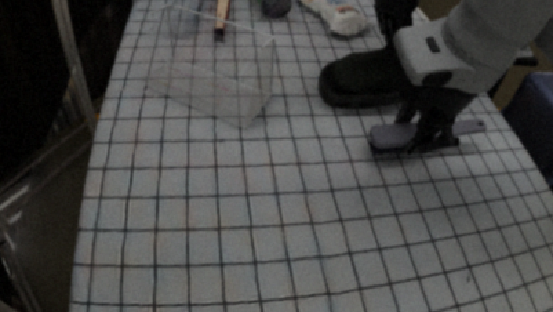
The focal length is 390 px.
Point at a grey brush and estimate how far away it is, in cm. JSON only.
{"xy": [393, 142], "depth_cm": 53.4}
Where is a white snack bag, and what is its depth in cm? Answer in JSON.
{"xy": [342, 13], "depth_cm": 79.6}
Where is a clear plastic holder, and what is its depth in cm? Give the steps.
Location: (199, 43)
Opposite edges: (194, 107), (222, 19)
Apparent span = √((222 − 194)² + (107 − 19)²) = 92 px
True span ≈ 14.0 cm
Depth = focal length × true span ÷ apparent span = 390 × 14.0 ÷ 92 = 59.3 cm
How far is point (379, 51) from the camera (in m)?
0.651
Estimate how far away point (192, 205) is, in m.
0.457
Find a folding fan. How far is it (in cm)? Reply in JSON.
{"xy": [224, 13], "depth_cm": 74.2}
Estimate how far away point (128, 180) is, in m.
0.463
